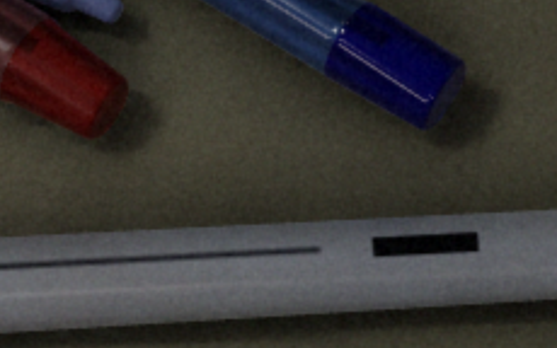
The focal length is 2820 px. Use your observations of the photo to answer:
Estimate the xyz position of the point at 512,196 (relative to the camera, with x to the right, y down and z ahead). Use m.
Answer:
(0.029, 0.003, 0.356)

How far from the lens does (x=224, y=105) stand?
0.36 m

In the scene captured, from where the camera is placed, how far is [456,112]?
0.36 metres

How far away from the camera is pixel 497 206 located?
355mm

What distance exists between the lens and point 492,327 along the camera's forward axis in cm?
34.8

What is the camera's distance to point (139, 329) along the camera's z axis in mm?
349

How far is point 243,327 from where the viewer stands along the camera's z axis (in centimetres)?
34.9

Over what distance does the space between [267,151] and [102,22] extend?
0.094 ft

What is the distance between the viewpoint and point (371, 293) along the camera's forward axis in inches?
13.43

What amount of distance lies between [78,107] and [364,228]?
0.04 metres

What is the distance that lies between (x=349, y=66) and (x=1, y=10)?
0.146ft

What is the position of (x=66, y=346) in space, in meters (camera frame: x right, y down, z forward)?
(-0.026, 0.021, 0.349)

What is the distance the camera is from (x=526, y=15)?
36.7 centimetres

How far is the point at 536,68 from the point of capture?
1.192 ft

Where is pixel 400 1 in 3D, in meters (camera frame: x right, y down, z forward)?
(0.016, -0.023, 0.368)
